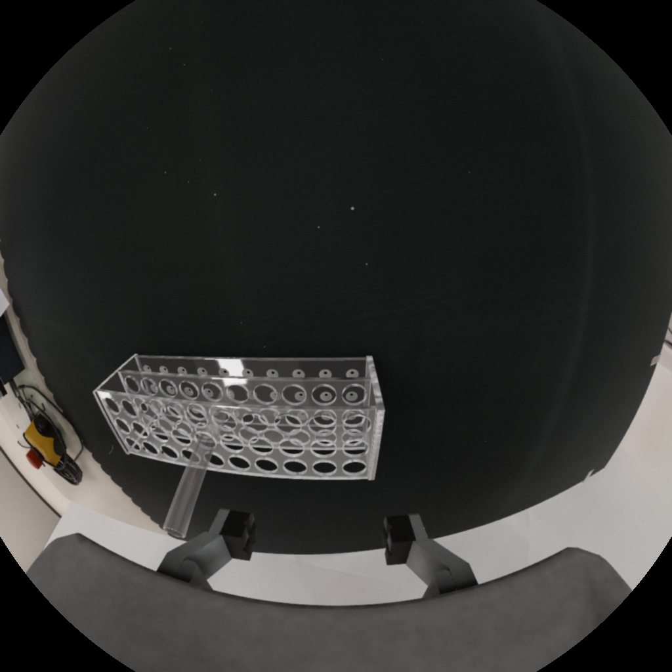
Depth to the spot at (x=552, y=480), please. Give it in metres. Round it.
0.37 m
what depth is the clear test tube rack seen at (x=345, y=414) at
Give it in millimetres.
173 mm
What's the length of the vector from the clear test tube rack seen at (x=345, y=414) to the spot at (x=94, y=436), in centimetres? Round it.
46 cm
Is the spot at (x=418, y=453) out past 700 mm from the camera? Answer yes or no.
no
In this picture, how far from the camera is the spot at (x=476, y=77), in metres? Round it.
0.13 m
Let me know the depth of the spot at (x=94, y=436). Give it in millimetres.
307 mm
